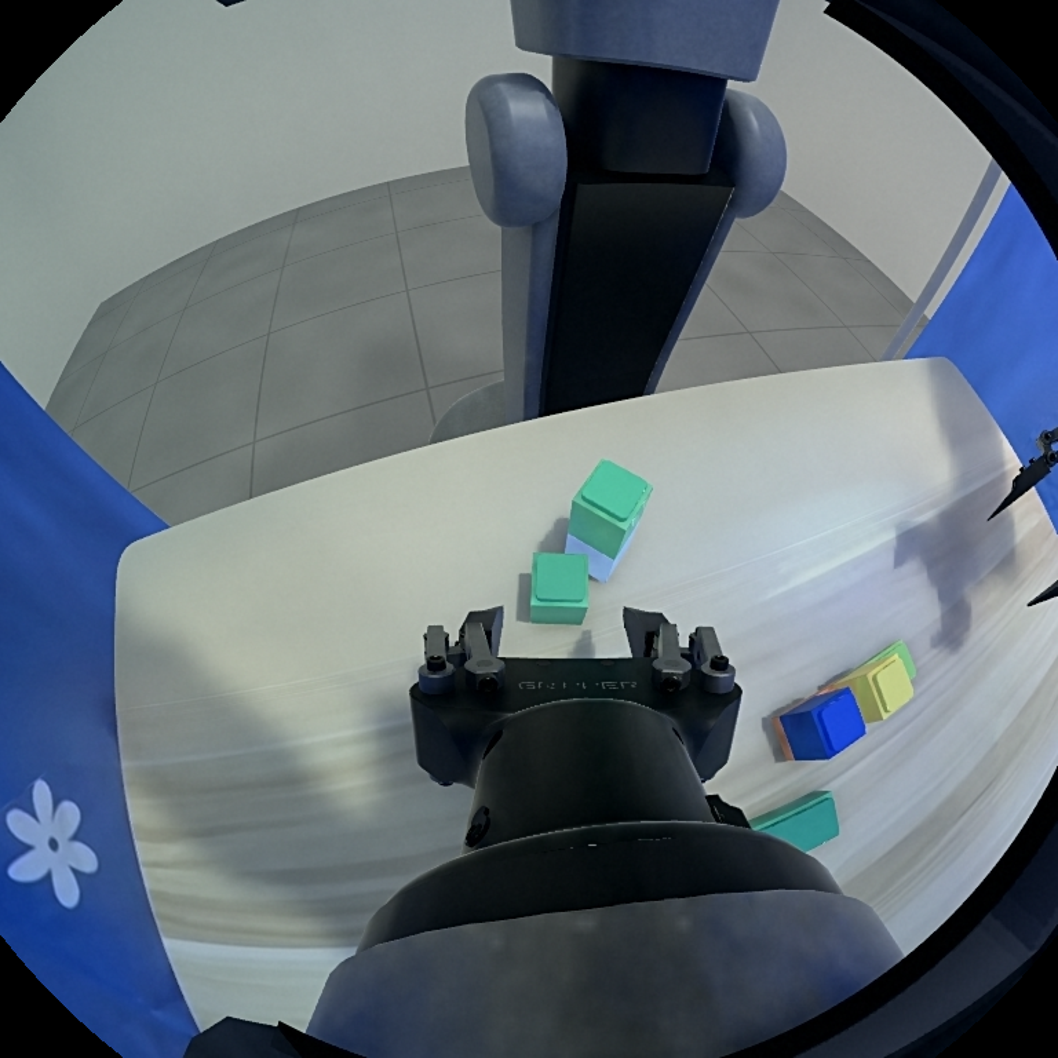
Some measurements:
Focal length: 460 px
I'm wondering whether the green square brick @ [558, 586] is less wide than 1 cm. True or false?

False.

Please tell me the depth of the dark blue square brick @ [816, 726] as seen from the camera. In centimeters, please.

20.0 cm.

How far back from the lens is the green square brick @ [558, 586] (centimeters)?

24.6 cm.

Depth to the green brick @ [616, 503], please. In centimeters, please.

22.4 cm.

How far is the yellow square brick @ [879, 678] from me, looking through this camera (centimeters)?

20.4 cm.

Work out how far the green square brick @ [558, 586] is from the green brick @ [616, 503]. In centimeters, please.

5.6 cm.

